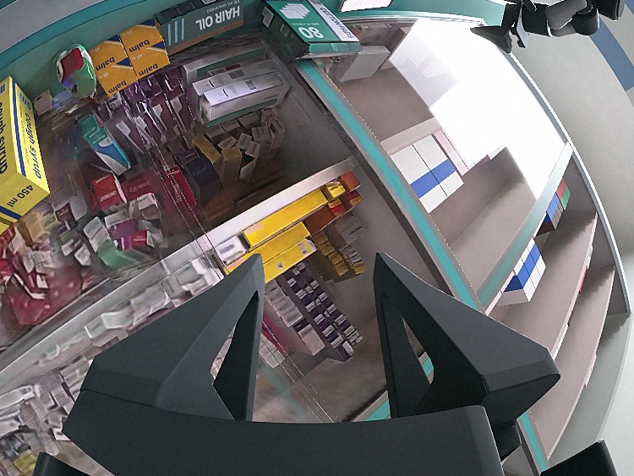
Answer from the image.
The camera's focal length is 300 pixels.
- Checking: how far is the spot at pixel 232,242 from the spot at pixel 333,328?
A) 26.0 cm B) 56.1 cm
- A
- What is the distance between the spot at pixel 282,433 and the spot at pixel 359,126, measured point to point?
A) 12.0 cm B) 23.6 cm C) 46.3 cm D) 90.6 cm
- C
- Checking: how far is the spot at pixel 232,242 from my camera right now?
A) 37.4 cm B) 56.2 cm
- A
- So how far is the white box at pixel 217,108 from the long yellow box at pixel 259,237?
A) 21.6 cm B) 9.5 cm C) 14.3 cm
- A
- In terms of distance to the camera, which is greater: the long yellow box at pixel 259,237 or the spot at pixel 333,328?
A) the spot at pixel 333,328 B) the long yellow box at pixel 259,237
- A
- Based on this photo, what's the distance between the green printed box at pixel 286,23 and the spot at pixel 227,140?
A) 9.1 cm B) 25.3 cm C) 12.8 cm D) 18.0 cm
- B
